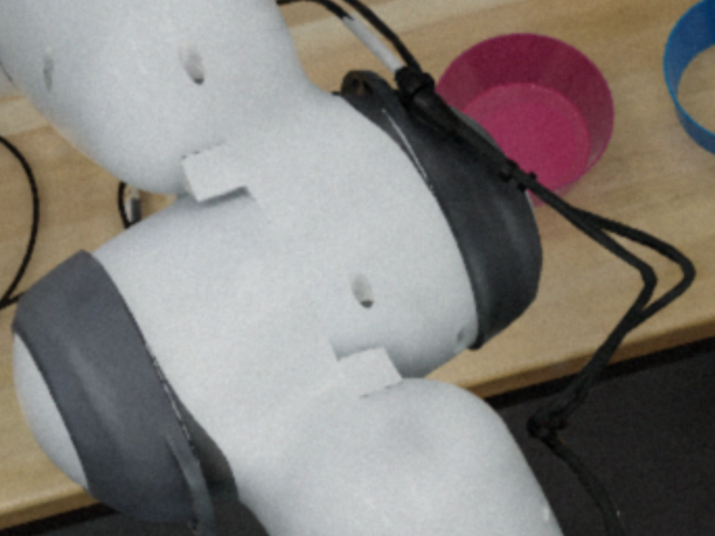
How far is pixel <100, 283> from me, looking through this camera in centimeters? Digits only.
67.3

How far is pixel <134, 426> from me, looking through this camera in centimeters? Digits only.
65.9

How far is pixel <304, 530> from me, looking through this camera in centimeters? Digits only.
64.8

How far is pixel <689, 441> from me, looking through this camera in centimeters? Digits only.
215.2

